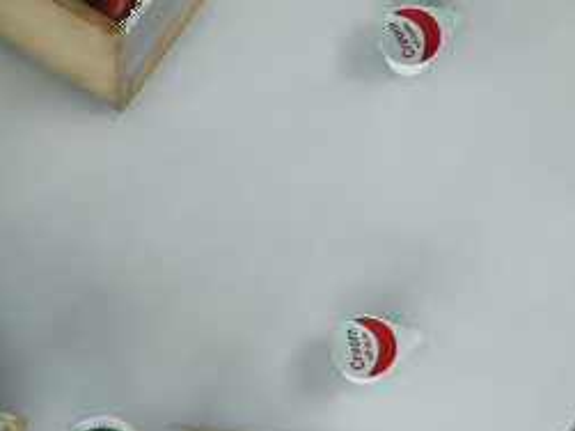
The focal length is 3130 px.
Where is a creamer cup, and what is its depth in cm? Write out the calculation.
Pixel: (402, 42)
Edge pixels: (390, 66), (429, 7)
Apparent span = √((429 - 390)² + (66 - 7)²) = 71 px
Physical span ≈ 3.8 cm
Distance from the camera = focal length · physical span / apparent span = 3130 · 3.8 / 71 = 167.5 cm
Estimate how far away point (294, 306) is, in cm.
162.5
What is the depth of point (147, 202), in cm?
163.3
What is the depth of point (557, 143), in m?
1.669
